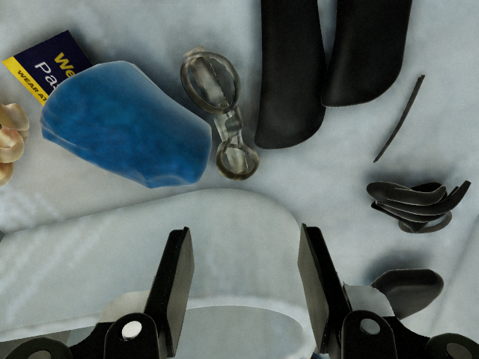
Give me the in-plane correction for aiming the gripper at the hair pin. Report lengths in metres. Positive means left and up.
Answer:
-0.083, 0.042
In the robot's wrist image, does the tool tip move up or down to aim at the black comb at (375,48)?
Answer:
up
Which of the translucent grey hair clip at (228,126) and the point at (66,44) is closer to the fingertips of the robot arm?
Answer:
translucent grey hair clip at (228,126)
